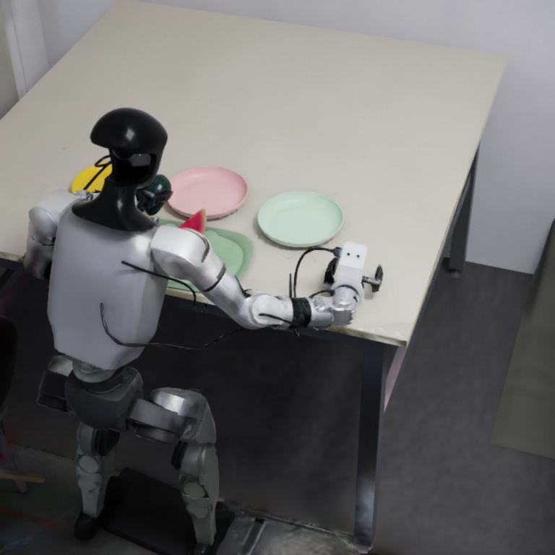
| true distance the spot at (446, 79) to the mint green plate at (287, 214) | 0.73 meters. |
| further back: the spot at (46, 442) or the mint green plate at (287, 214) | The spot at (46, 442). |
| distant one of the spot at (446, 79), the spot at (71, 332) | The spot at (446, 79). |
| range delta the spot at (435, 10) minus the spot at (340, 332) | 0.81 meters. |
| the spot at (435, 10)–the spot at (71, 332) distance | 1.53 meters. |
| lens-to-spot at (164, 553) distance | 2.66 meters. |
| depth reading for the spot at (264, 459) | 2.90 meters. |
